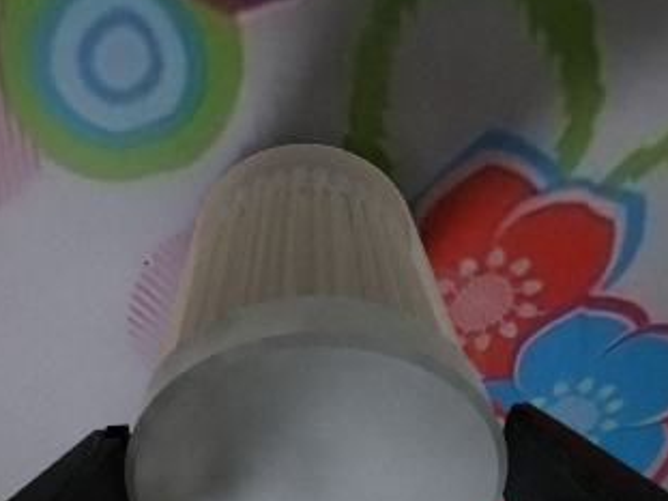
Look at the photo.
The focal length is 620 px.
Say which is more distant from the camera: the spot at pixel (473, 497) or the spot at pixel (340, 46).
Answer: The spot at pixel (340, 46), by depth.
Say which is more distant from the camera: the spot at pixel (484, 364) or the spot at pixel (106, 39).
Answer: The spot at pixel (484, 364), by depth.
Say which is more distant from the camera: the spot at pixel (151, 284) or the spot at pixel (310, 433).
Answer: The spot at pixel (151, 284), by depth.
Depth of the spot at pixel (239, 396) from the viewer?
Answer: 8.1 centimeters.
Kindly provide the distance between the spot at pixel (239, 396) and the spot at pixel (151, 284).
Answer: It comes to 8.2 centimeters.
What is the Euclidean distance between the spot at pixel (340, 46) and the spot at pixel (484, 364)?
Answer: 9.4 centimeters
